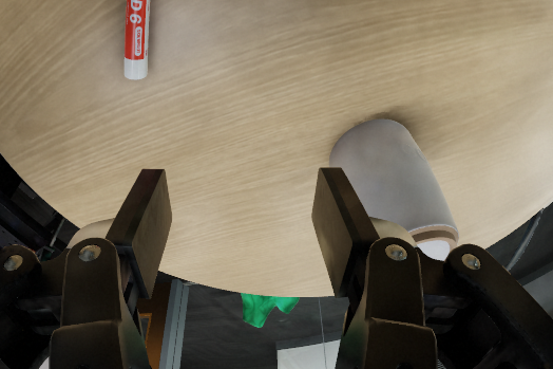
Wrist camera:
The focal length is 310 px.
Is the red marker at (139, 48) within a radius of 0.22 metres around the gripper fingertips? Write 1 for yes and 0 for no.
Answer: 1
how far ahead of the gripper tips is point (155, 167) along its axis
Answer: For the fingertips to be even with point (155, 167), the arm must advance 0.172 metres.
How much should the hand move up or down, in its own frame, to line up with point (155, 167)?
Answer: The up/down offset of point (155, 167) from the tool axis, in the end effector's frame, is 0.086 metres down.
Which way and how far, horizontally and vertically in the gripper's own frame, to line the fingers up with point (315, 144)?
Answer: To line the gripper up with point (315, 144) in its own frame, it should move 0.068 metres right and 0.055 metres down.
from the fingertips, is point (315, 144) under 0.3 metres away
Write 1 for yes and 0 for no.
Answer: 1
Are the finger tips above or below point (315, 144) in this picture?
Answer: The finger tips appear below point (315, 144) in the picture.
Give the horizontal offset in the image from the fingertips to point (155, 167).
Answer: In the left-right direction, point (155, 167) is displaced from the claw by 0.086 metres left.
